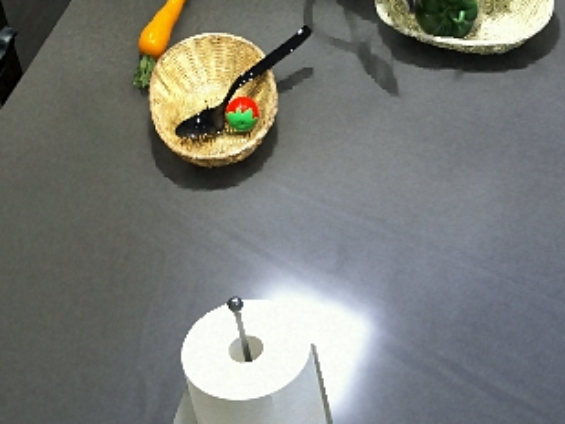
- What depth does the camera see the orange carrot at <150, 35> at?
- 382 cm
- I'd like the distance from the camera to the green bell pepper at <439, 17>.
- 375 cm
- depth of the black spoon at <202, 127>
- 373 cm
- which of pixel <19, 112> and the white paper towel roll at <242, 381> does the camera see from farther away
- Pixel <19, 112>
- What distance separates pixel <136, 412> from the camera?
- 343 cm
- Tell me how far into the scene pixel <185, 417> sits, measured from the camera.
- 324 cm
